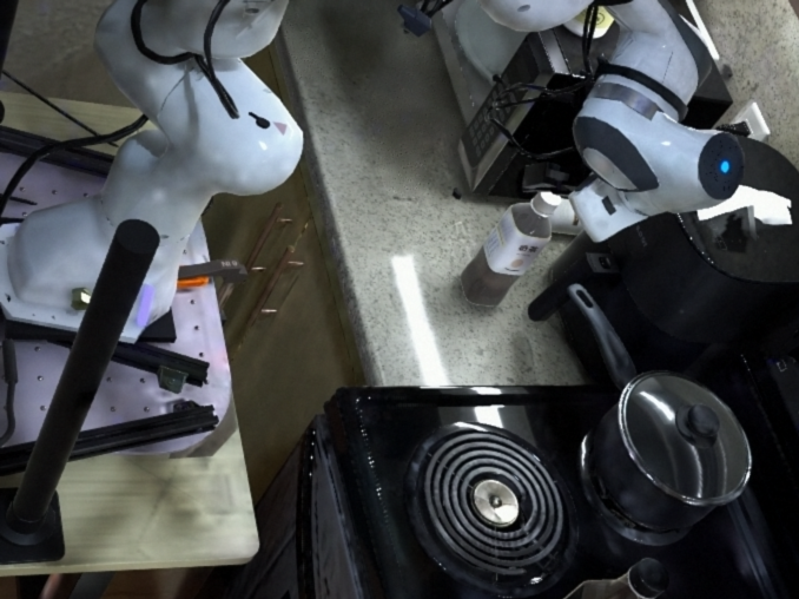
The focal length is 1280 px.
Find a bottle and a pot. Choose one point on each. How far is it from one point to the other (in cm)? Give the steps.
Bottle: at (481, 271), depth ≈ 176.1 cm
Pot: at (644, 504), depth ≈ 158.8 cm
Offset in the image plane ≈ 35.8 cm
Depth offset = 176.1 - 158.8 = 17.3 cm
Distance = √(offset in the image plane² + depth offset²) = √(35.8² + 17.3²) = 39.8 cm
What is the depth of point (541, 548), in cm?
155.0
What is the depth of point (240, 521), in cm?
150.1
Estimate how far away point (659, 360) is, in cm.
174.5
